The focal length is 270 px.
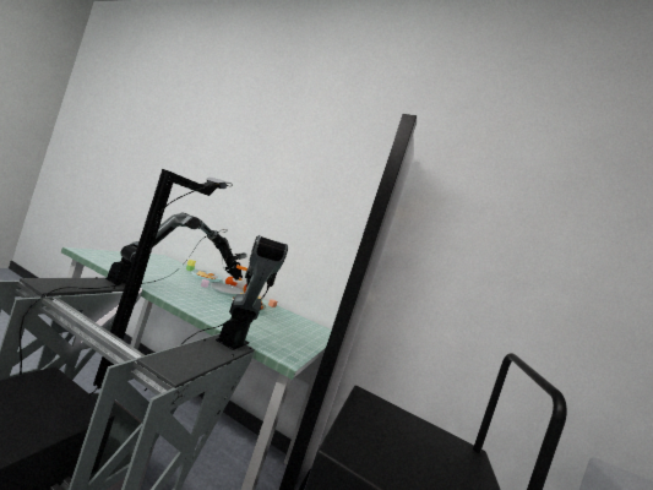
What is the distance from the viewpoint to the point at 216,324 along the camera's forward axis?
41.97 inches

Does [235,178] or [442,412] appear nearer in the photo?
[442,412]

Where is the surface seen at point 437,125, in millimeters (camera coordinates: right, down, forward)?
(574, -622, 1434)

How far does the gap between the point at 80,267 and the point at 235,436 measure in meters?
1.24

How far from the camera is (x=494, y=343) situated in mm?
1260

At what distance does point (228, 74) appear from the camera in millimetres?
1917

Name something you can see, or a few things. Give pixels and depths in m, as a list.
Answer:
- black box [429,452]: 0.822 m

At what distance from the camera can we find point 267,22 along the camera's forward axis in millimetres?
1853

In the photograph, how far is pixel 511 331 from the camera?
4.082ft

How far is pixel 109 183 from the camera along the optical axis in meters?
2.20

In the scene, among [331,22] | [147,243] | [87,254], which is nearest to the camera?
[147,243]

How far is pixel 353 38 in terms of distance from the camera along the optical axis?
1.64 metres

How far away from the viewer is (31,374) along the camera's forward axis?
2.636 ft

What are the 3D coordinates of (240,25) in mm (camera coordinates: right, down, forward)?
(-620, -1572, 1927)

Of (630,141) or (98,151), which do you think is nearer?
(630,141)

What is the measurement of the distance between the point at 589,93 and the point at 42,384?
233.2 centimetres

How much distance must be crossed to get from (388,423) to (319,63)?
1.91 m

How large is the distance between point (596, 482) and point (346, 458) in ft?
2.59
